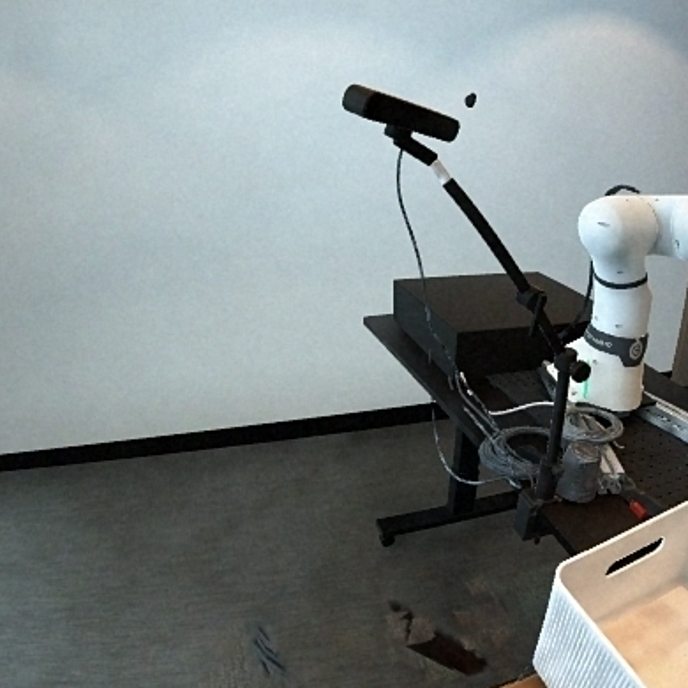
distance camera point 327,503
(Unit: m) 2.0
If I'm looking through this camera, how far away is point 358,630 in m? 1.4
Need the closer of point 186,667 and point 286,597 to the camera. point 186,667
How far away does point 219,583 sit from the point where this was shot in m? 1.6
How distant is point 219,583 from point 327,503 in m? 0.5
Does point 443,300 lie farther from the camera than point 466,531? No.
